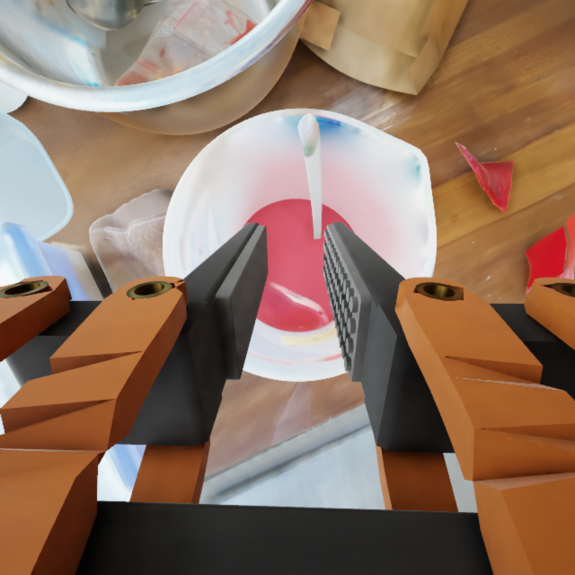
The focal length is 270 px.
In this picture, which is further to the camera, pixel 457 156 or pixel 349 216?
pixel 457 156

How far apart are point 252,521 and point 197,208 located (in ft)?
0.419

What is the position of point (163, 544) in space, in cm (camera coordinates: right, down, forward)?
(-0.8, 1.6, 1.7)

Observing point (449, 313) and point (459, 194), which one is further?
point (459, 194)

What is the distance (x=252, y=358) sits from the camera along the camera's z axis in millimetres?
116

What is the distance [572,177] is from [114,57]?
0.423 meters

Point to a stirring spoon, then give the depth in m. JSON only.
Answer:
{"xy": [310, 136], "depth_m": 0.116}

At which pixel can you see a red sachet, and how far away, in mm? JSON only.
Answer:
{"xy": [498, 183], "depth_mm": 230}

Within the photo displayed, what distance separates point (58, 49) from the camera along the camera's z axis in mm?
224

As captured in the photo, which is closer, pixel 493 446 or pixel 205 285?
pixel 493 446

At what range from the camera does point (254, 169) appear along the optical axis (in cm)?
14.2

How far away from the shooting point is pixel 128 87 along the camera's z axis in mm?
146

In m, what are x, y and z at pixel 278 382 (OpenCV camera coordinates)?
(-0.009, 0.085, 0.247)

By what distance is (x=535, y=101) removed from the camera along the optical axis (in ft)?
0.789

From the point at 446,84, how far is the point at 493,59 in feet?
0.152

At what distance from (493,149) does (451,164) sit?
0.039 meters

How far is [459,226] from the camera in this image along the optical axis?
24.2cm

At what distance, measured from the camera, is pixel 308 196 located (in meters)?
0.190

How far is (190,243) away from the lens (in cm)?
13.0
